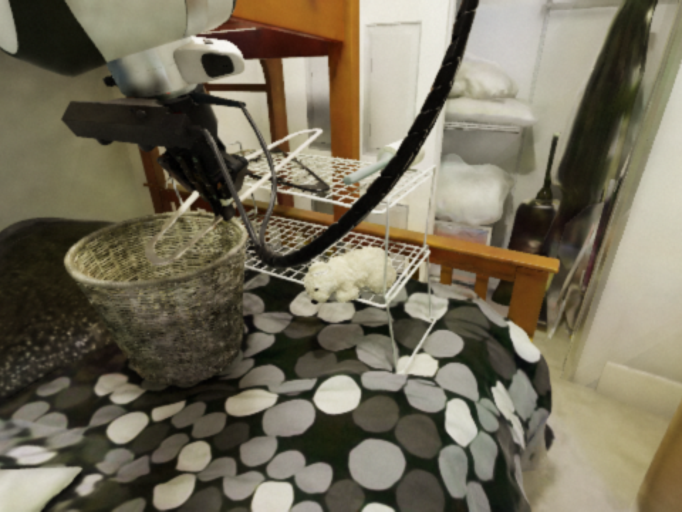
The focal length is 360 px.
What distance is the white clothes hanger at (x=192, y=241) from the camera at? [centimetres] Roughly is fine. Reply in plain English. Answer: Roughly 49 cm.
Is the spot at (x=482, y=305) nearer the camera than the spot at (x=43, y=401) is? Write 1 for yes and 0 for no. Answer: 0
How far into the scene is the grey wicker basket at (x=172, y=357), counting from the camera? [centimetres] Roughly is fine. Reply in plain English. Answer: Close to 67 cm.
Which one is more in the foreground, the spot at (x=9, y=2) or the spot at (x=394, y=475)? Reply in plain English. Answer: The spot at (x=9, y=2) is closest.
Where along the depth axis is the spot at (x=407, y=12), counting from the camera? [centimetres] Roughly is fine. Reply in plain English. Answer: It's about 152 cm away.
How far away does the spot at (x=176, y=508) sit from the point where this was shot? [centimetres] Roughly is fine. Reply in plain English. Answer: Approximately 50 cm.
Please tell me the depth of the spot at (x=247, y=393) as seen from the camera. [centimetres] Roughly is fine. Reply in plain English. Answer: About 67 cm.
